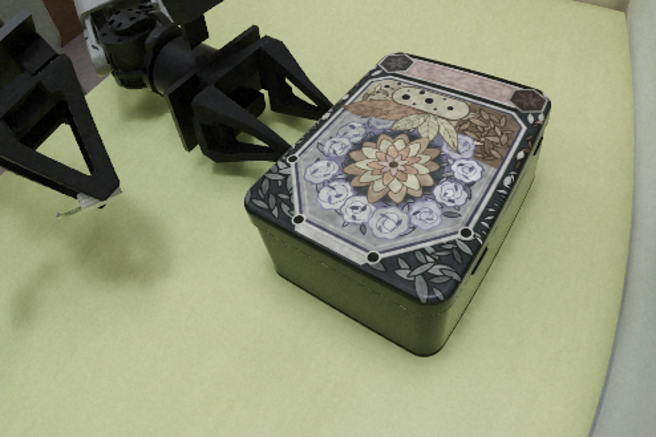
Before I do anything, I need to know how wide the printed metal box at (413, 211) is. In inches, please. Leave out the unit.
5.3
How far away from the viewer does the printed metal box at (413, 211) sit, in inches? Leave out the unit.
8.4
